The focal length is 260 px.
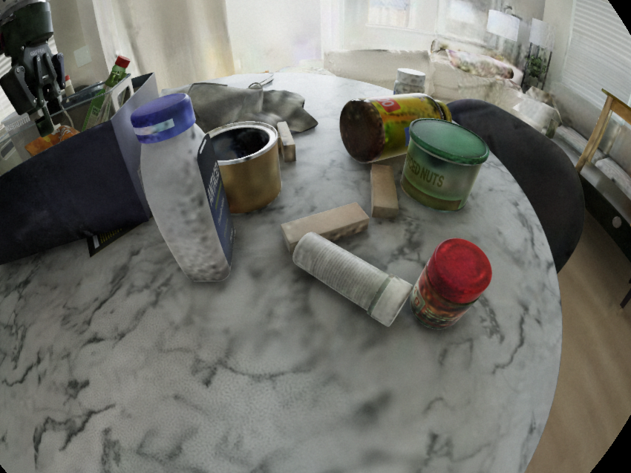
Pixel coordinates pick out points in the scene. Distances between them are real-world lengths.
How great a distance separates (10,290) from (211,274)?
12.13 inches

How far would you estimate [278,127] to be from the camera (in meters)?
0.336

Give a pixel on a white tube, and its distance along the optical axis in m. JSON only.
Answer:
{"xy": [344, 268], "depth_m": 0.178}

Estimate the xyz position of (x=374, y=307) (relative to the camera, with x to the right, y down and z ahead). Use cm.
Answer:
(3.8, 4.6, 16.4)

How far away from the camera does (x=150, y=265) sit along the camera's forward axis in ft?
0.687

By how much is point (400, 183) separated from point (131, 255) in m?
0.302

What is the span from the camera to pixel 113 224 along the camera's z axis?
8.97 inches

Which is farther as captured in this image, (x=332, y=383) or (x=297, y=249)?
(x=297, y=249)

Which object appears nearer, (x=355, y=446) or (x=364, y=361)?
(x=355, y=446)

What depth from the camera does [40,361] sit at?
0.126 metres

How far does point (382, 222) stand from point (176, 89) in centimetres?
29.7

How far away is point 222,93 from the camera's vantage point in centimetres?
26.8

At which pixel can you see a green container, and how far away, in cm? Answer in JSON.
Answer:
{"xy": [468, 150], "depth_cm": 21.7}

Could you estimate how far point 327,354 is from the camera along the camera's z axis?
0.165m

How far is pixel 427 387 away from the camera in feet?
0.478

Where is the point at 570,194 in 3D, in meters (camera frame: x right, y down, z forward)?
(0.415, -0.060, 0.282)

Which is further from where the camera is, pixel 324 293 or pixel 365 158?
pixel 365 158

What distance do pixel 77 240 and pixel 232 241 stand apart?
21.5 centimetres

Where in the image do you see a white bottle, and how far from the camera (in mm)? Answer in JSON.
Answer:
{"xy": [190, 193], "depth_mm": 136}

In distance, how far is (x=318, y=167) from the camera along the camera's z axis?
1.021 feet

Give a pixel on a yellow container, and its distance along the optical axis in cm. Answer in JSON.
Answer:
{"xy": [365, 133], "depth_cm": 27.6}
